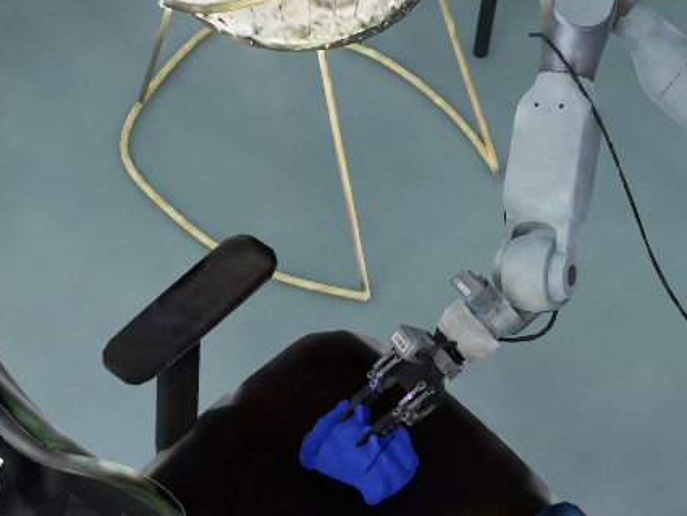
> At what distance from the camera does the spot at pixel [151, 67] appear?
Roughly 5.52 m.
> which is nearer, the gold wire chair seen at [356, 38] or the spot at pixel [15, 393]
The spot at pixel [15, 393].
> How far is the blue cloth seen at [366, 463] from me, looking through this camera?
Roughly 4.46 m.
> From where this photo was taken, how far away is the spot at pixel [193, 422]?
Roughly 4.63 m.
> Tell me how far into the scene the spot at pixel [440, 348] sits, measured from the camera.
Roughly 4.43 m.
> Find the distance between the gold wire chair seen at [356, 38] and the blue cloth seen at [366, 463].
Roughly 0.84 m.
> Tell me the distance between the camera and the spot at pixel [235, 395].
Roughly 4.66 m.
